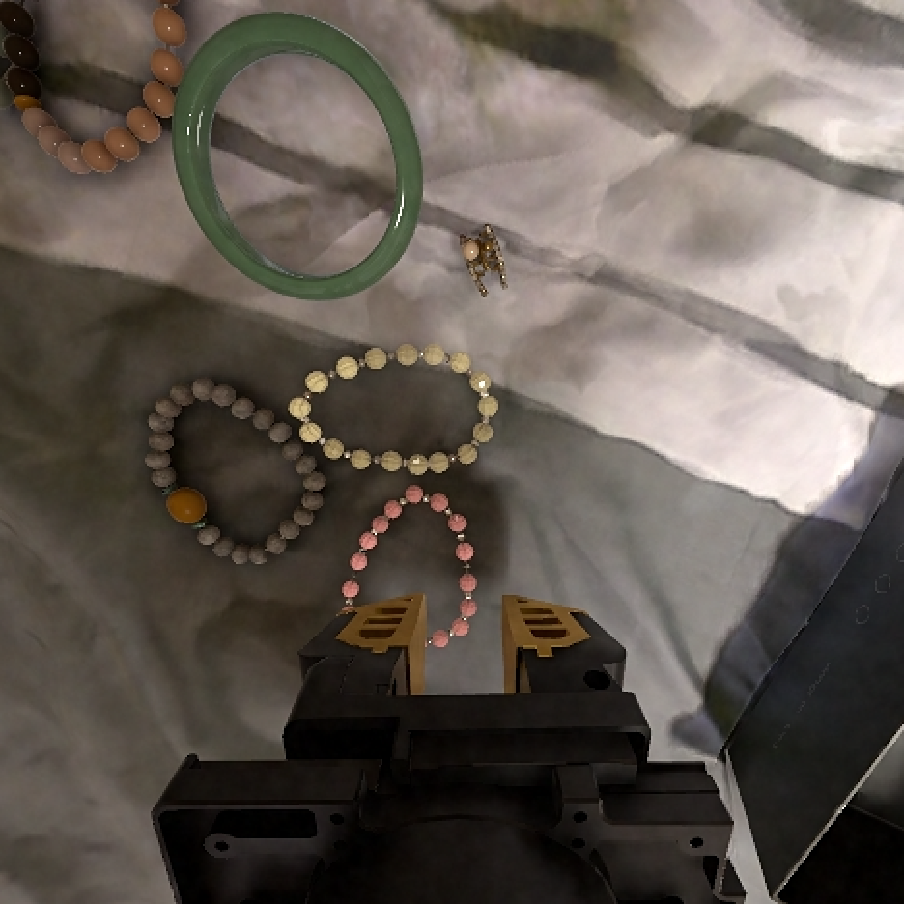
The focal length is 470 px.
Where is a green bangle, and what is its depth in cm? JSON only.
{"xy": [281, 33], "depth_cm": 12.7}
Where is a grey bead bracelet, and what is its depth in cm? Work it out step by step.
Position in the image: (190, 501)
Endpoints: (158, 398), (297, 536)
Size in pixels = sqrt((297 - 158)**2 + (536 - 398)**2) = 196 px
True size ~ 7.3 cm
Depth = focal length * true size / size in pixels = 470 * 7.3 / 196 = 17.5 cm
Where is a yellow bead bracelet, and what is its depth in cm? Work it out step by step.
Position in the image: (308, 435)
Endpoints: (290, 409), (495, 409)
Size in pixels = 495 - 290 = 205 px
True size ~ 7.6 cm
Depth = focal length * true size / size in pixels = 470 * 7.6 / 205 = 17.4 cm
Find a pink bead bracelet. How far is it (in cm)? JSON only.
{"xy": [443, 638], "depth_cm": 19.3}
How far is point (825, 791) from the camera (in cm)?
17.9
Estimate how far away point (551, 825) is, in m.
0.079
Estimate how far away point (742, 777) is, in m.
0.231
